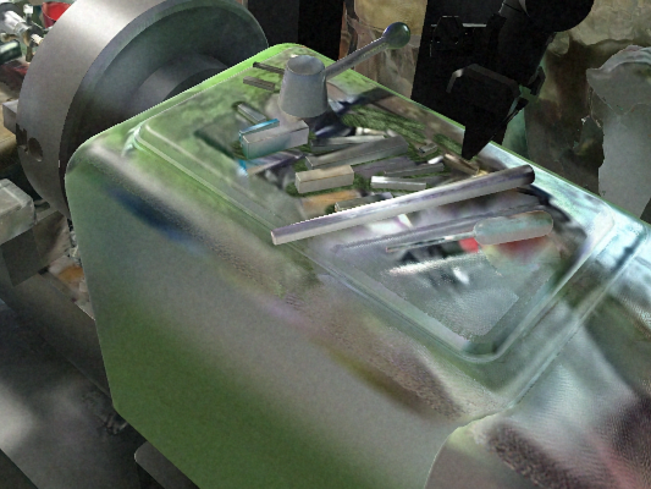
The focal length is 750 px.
Of the rectangular block at pixel 264,138 and pixel 218,5, the camera is closer to the rectangular block at pixel 264,138.
Depth comparison of the metal gear lever at pixel 305,100 and pixel 163,98: the farther is pixel 163,98.
The scene depth at the grey tool shank at pixel 329,144 is 80.7 centimeters.
The grey tool shank at pixel 329,144 and the rectangular block at pixel 264,138 are 7.2 centimeters apart.
Along the camera's viewing axis, the screwdriver at pixel 527,220 is 71.4 centimeters out.
Behind pixel 500,230, at a greater camera distance, sits pixel 56,169, by 26.0 centimeters.
Given pixel 391,67 and pixel 442,241, the farther one from the lens is pixel 391,67.
The long silver steel rod at pixel 360,215 has a depth from the camera of 71.6 centimeters.
